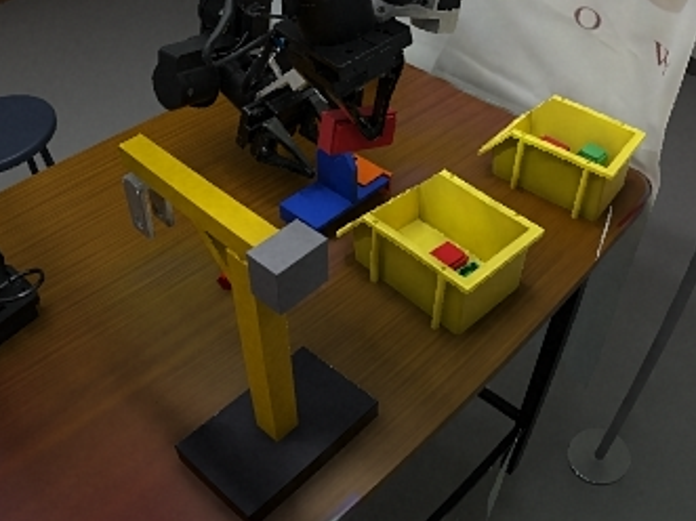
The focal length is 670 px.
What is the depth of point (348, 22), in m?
0.459
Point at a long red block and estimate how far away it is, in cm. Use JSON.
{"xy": [337, 131], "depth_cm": 52.6}
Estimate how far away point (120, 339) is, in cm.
60.3
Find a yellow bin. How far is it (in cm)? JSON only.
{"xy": [558, 120], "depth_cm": 86.1}
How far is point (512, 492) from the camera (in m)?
1.224
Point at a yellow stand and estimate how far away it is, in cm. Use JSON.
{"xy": [274, 417], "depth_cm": 48.0}
